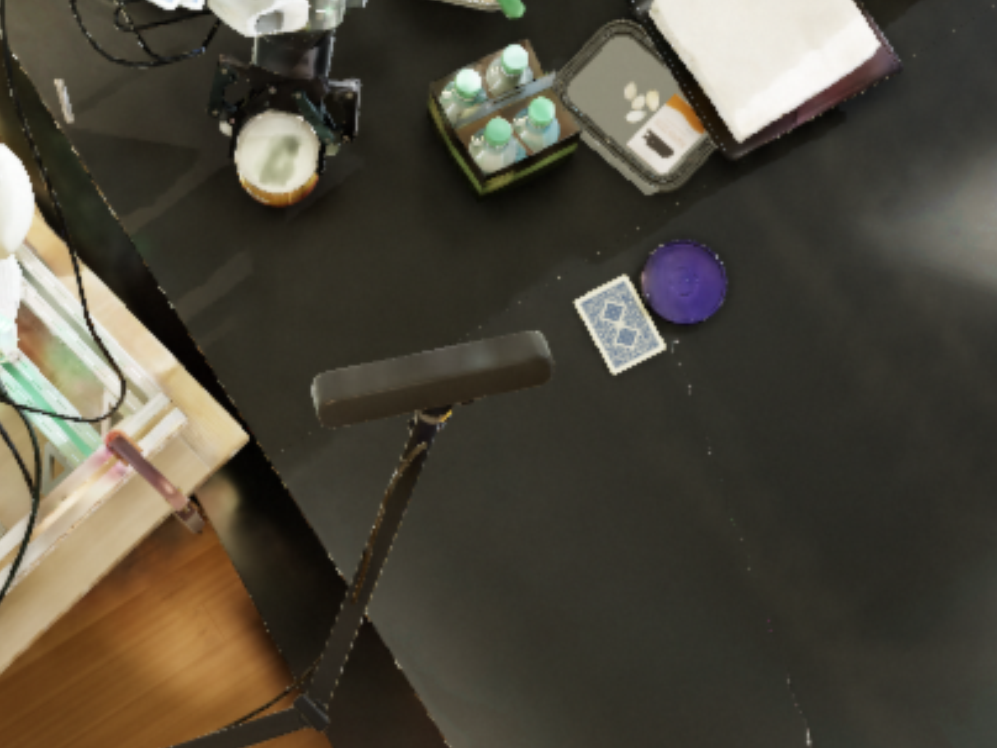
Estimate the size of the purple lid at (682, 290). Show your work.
True size ≈ 9.2 cm
Edge pixels: (682, 239), (682, 325)
Size in pixels = 325 − 239 = 86 px
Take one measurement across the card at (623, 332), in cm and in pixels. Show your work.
True size ≈ 8.6 cm
Edge pixels: (599, 287), (638, 360)
Size in pixels = √((638 − 599)² + (360 − 287)²) = 83 px
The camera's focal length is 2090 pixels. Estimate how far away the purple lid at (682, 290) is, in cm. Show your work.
Depth = focal length × true size ÷ size in pixels = 2090 × 9.2 ÷ 86 = 223.6 cm
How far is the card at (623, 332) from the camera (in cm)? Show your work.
Depth = focal length × true size ÷ size in pixels = 2090 × 8.6 ÷ 83 = 216.6 cm
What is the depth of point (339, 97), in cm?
205.0
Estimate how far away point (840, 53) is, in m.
2.145
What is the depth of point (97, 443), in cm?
202.8
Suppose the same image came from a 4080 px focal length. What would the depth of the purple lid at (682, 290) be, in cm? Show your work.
Depth = focal length × true size ÷ size in pixels = 4080 × 9.2 ÷ 86 = 436.5 cm
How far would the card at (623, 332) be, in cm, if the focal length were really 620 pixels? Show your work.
Depth = focal length × true size ÷ size in pixels = 620 × 8.6 ÷ 83 = 64.2 cm
